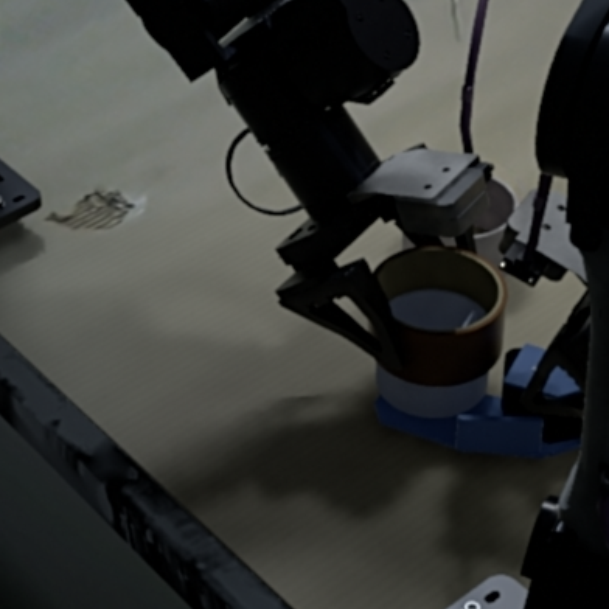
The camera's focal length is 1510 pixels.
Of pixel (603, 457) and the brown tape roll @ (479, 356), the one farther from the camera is the brown tape roll @ (479, 356).
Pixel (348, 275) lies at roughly 89 centimetres from the camera.
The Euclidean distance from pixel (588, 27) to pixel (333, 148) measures 41 centimetres.
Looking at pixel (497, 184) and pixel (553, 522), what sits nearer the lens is pixel (553, 522).
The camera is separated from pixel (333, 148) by 92 centimetres.
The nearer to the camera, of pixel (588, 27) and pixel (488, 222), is pixel (588, 27).
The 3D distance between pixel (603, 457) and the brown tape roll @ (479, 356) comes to 31 centimetres.
